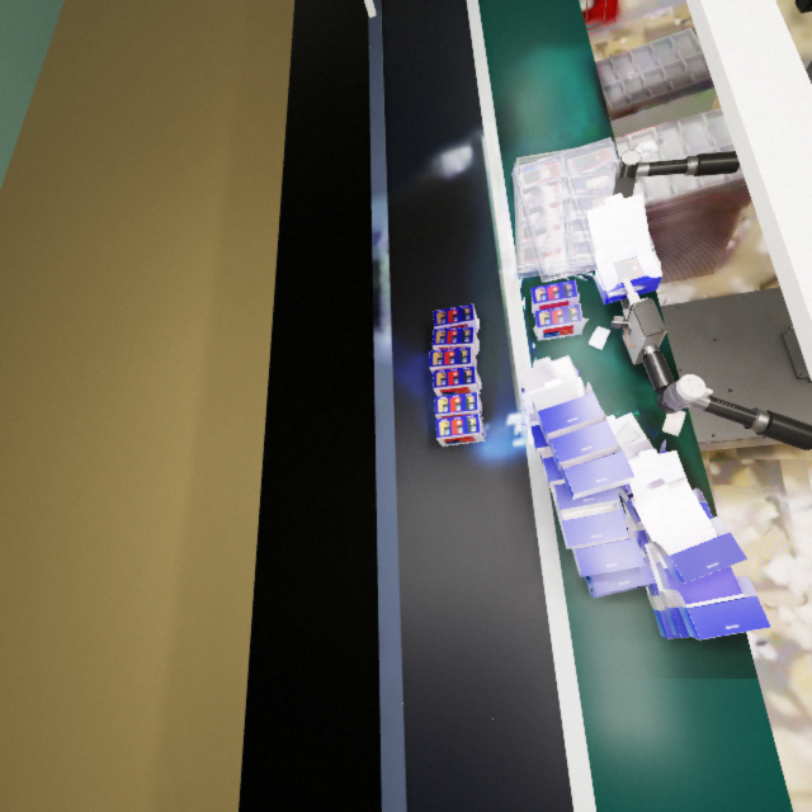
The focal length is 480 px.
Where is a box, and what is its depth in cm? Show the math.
Location: (449, 432)
Endpoints: (436, 432), (485, 426)
Apparent span = sqrt((485 - 436)^2 + (432 - 426)^2) = 49 px
Physical span ≈ 14.4 cm
Distance from the camera = focal length * physical span / apparent span = 480 * 14.4 / 49 = 141.1 cm
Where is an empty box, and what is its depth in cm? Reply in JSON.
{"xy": [714, 607], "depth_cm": 90.5}
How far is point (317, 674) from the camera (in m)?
1.27
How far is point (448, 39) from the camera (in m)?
1.97
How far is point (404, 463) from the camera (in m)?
1.41
